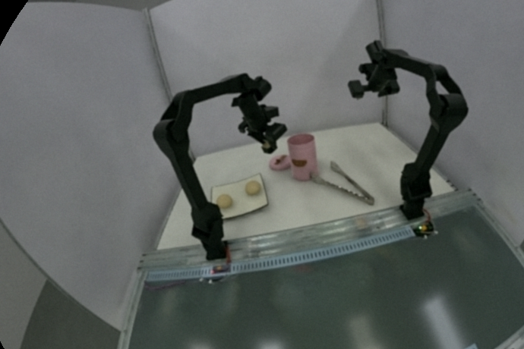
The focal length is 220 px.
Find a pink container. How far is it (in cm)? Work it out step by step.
Location: (305, 145)
Edges: (299, 133), (306, 181)
Apparent size = √((306 - 299)² + (181 - 133)²) = 49 px
True size ≈ 18.8 cm
Distance = focal length × true size / apparent size = 220 × 18.8 / 49 = 84.4 cm
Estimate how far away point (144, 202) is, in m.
0.750
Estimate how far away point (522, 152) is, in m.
0.388
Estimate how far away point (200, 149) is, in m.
1.257
